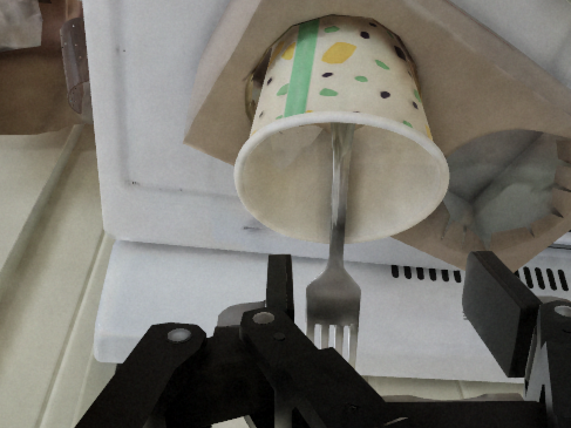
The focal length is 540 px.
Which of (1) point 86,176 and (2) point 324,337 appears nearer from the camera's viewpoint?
(2) point 324,337

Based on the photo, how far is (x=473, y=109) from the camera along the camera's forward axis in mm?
252

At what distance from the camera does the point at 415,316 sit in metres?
0.42

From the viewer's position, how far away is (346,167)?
9.96 inches

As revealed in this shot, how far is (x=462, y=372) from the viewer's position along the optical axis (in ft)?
1.39

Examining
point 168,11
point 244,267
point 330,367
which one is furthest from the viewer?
point 244,267

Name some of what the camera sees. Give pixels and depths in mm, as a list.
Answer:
- silver fork (331,293): 261 mm

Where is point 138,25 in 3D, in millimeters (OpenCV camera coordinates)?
(-80, -103, 300)

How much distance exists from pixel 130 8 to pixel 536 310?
25.6 centimetres

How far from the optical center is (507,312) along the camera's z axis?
0.453ft

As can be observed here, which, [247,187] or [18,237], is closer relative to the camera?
[247,187]

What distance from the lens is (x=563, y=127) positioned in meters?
0.26

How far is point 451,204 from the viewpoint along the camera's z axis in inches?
14.45

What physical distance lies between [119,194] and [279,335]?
11.35 inches

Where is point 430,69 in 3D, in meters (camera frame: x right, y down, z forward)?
(0.065, -0.064, 0.238)

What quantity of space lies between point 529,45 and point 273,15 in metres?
0.17

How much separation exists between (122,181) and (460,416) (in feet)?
1.04

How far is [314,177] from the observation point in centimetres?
27.3
